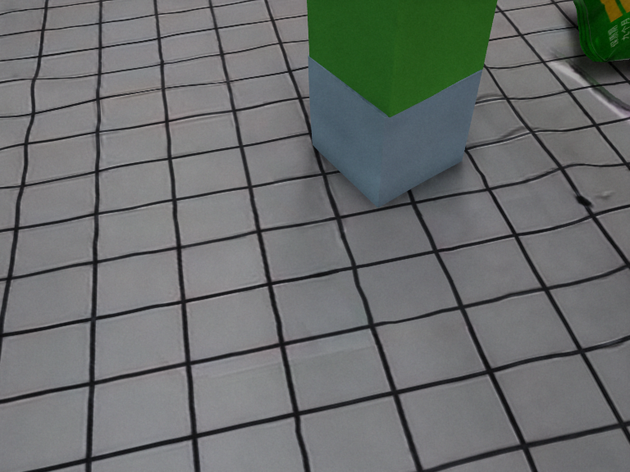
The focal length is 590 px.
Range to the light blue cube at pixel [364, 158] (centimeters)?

roughly 34.3 centimetres

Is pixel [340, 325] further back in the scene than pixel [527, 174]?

nope

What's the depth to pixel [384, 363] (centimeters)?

roughly 29.1 centimetres

